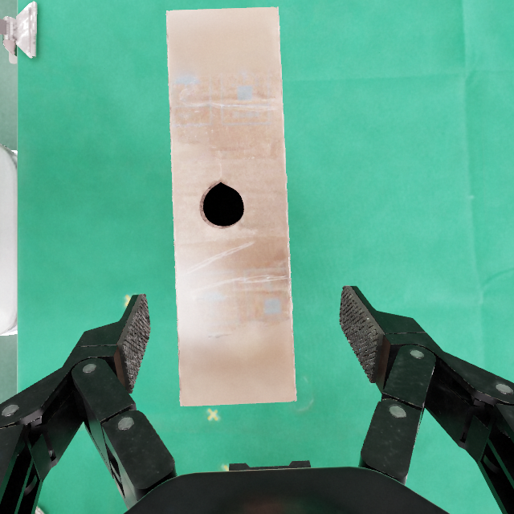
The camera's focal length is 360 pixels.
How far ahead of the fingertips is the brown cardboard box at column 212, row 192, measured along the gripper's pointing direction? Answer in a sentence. I'd say 5.2cm.
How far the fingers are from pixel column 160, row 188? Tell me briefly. 26.9cm in a straight line.
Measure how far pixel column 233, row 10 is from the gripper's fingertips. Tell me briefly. Estimated at 13.1cm.
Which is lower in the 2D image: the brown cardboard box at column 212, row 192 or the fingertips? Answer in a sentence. The fingertips are lower in the 2D image.
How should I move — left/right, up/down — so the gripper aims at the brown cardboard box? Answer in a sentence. You'd go 1.5cm left and 3.8cm up.
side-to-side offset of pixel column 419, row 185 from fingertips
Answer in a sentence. I'd say 21.5cm right.
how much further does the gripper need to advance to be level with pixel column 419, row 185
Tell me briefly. Looks like 25.5cm.
